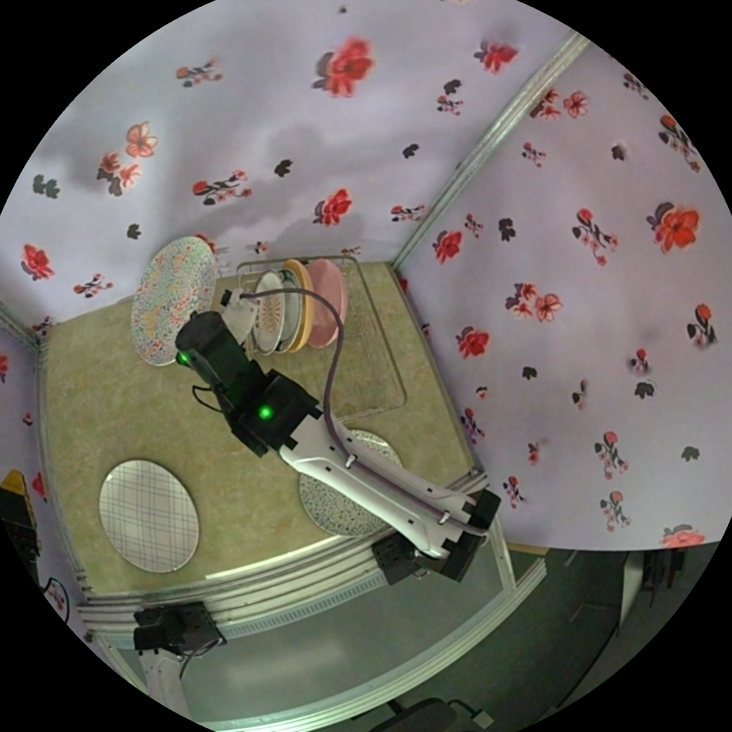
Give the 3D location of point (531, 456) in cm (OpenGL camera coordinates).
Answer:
(42.3, -23.1, -58.1)

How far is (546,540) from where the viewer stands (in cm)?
53.9

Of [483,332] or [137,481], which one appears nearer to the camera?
[137,481]

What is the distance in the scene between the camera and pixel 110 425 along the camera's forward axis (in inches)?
16.19

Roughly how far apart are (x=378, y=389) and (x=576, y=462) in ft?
1.731

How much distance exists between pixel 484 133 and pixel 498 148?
50 mm

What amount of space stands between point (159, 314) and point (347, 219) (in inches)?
19.18

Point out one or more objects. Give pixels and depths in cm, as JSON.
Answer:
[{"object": "large white plate", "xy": [141, 498], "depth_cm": 39.0}, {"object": "silver wire dish rack", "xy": [372, 301], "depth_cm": 63.6}]

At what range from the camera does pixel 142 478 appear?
1.334 ft

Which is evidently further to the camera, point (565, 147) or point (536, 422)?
point (536, 422)

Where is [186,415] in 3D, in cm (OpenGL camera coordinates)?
(-39.0, -10.8, -49.8)

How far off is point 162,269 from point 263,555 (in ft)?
2.074

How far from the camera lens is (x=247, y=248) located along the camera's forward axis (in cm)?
57.7

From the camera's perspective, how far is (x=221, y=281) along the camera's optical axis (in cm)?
62.6

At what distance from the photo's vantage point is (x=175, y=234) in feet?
1.412

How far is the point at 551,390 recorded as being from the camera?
51.1 cm

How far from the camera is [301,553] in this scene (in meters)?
0.499
